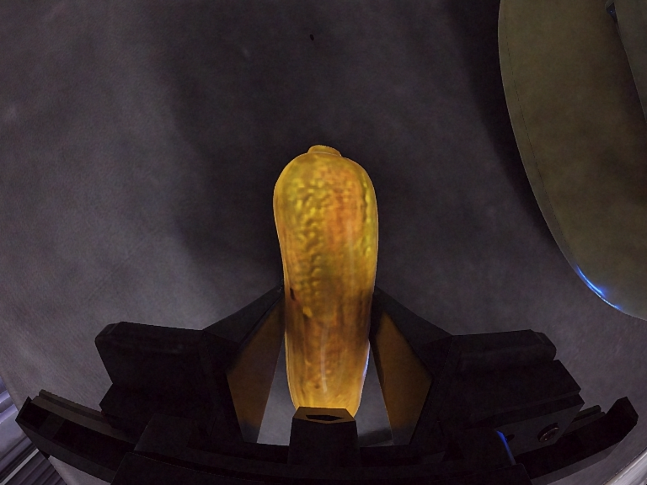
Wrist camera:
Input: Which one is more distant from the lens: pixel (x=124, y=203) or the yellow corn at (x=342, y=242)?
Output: pixel (x=124, y=203)
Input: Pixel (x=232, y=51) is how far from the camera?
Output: around 136 mm
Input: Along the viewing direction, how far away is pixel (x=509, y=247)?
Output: around 149 mm
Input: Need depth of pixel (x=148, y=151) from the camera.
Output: around 142 mm
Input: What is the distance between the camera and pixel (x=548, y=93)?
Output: around 85 mm
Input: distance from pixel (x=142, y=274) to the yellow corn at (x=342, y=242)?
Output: around 116 mm
